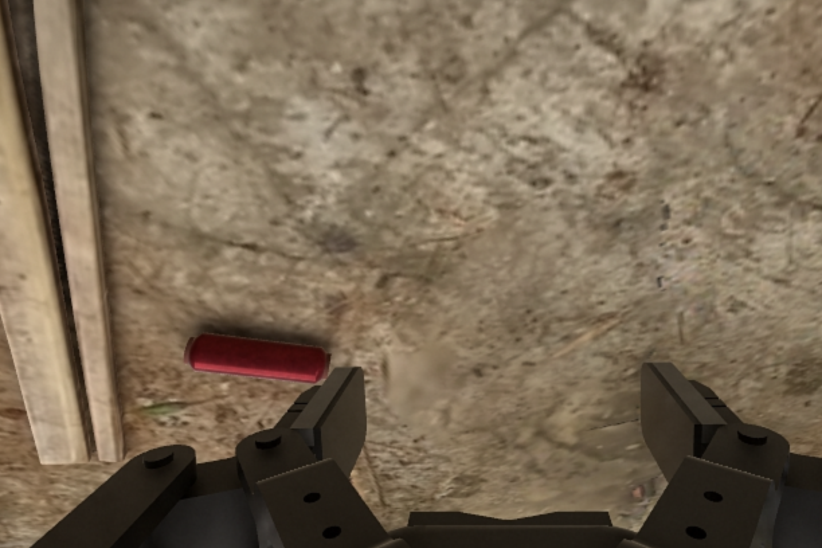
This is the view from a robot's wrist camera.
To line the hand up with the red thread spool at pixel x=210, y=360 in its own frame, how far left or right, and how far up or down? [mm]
It's 114 millimetres to the left and 14 millimetres down in the gripper's frame.
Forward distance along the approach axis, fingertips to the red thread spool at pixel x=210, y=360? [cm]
Around 5.7 centimetres to go.
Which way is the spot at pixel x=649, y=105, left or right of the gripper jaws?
Right.
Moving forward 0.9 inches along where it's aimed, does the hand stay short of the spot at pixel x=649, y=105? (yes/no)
yes
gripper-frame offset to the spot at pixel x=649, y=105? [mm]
The fingertips will meet the spot at pixel x=649, y=105 after a gripper-frame move of 51 millimetres to the right, 83 millimetres up and 48 millimetres forward.
